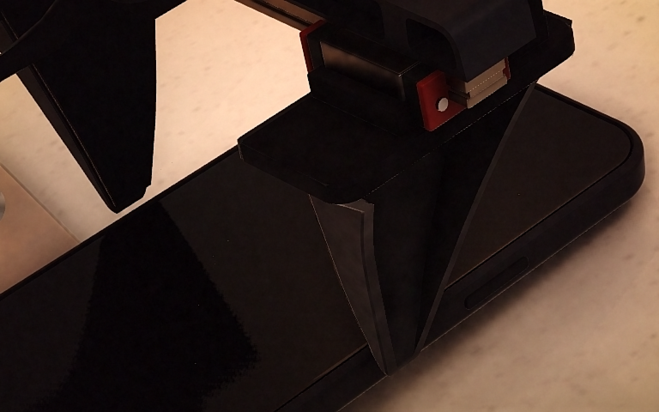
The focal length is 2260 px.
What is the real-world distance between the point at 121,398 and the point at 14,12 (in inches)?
3.40

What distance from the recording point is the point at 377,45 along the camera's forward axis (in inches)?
15.60

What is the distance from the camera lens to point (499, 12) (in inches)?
15.06

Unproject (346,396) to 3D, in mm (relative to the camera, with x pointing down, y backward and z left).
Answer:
(39, -464, -3)

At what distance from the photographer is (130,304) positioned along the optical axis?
0.489m

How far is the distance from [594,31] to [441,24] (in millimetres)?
190

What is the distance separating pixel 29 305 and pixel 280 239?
0.057m

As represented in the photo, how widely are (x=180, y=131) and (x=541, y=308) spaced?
0.126 metres

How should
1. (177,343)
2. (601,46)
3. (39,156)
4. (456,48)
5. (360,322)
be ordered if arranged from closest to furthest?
1. (456,48)
2. (360,322)
3. (177,343)
4. (601,46)
5. (39,156)

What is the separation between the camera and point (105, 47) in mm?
500

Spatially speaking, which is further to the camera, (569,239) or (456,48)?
(569,239)

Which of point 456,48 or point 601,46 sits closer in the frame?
point 456,48

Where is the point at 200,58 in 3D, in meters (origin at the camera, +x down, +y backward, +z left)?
(-0.039, -0.603, 0.034)

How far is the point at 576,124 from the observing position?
1.700ft

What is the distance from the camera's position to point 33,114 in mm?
608

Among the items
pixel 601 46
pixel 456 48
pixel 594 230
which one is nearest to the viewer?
pixel 456 48

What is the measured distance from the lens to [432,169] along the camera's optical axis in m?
0.440

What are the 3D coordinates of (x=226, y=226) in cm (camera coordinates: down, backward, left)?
(0.5, -50.7, 2.3)

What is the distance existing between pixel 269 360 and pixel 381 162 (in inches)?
3.67

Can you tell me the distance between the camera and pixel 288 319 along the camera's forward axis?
47.7 cm

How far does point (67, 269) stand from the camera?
50.2 centimetres

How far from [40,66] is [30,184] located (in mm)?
100
